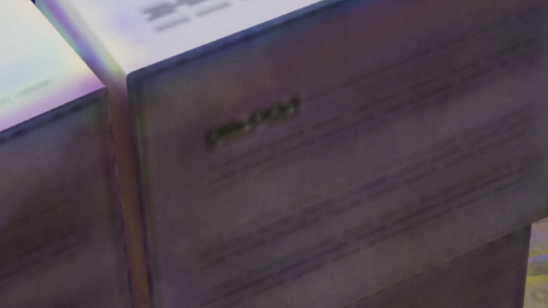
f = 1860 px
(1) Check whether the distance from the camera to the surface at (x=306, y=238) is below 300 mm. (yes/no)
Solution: no
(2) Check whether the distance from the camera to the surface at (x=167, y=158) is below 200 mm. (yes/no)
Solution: no
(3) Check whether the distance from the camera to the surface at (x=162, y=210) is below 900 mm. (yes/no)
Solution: yes
